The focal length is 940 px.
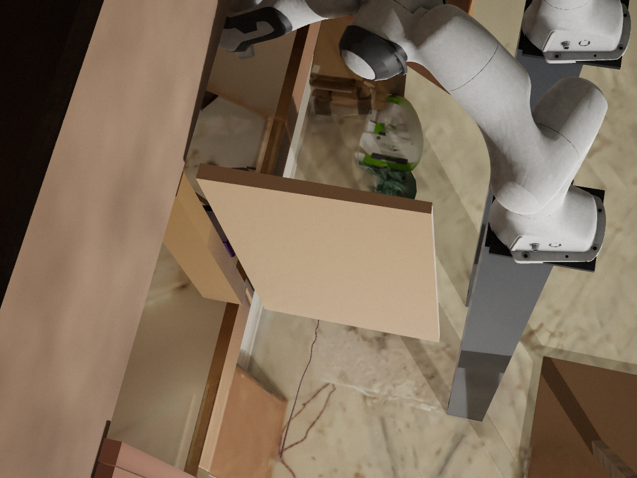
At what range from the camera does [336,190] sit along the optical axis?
1.301 metres

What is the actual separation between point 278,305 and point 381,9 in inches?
26.87

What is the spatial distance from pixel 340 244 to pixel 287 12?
0.430m

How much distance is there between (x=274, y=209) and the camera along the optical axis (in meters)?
1.382

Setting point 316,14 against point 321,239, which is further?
point 316,14

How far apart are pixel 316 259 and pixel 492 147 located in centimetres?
34.0

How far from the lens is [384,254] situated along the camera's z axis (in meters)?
1.473

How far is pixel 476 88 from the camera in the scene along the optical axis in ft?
4.755

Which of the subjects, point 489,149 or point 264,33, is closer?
point 489,149

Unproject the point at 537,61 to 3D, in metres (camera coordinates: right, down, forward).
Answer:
(0.471, -0.381, 2.023)

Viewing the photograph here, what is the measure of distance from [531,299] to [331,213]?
901mm

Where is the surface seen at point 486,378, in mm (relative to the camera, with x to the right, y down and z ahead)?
(526, 436, 2955)

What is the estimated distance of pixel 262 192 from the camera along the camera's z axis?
1.325m

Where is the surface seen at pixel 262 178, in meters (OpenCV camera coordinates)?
(-0.079, -0.084, 1.317)

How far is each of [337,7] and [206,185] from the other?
0.391m

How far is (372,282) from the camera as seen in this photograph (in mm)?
1624

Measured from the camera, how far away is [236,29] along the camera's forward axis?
67.79 inches

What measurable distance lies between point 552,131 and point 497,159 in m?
0.096

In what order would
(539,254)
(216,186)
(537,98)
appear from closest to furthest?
(216,186) → (539,254) → (537,98)

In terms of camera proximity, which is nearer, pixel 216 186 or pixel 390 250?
pixel 216 186

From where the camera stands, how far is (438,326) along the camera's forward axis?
1837 mm

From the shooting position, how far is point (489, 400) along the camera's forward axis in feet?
10.741

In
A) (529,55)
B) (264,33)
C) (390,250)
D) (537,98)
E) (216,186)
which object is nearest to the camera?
(216,186)
